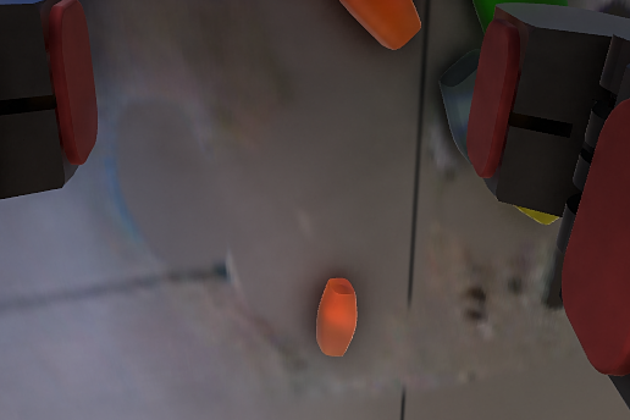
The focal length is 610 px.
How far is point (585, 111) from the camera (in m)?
0.123
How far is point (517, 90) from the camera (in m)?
0.129
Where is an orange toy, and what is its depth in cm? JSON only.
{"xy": [330, 335], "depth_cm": 23.8}
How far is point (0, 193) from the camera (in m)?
0.127
